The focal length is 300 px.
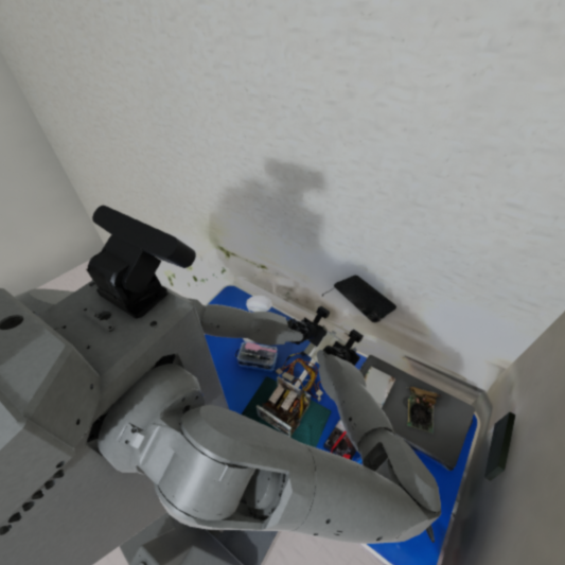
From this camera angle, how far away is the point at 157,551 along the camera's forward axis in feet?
2.96

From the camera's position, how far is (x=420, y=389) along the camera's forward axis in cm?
114.1

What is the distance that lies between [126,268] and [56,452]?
8.51 inches

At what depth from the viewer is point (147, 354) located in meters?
0.41

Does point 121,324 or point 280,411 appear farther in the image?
point 280,411

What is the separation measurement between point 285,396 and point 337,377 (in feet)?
1.24

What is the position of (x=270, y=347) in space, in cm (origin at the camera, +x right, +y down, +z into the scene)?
(-5.2, 27.9, 130.4)

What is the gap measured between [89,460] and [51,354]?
0.18 m

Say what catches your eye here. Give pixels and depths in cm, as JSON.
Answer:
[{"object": "grey closed laptop", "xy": [446, 436], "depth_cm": 103.9}]

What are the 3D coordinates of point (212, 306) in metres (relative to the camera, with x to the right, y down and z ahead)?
(-0.230, 0.081, 0.989)

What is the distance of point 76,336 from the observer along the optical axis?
408 millimetres

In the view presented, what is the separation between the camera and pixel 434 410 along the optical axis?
3.614 ft

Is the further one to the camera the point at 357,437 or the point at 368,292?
the point at 368,292

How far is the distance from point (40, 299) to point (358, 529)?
2.120 feet

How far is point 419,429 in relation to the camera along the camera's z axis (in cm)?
105.6

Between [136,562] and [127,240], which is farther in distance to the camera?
[136,562]

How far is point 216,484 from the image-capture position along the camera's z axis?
35.4cm

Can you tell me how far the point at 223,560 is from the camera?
3.462 ft
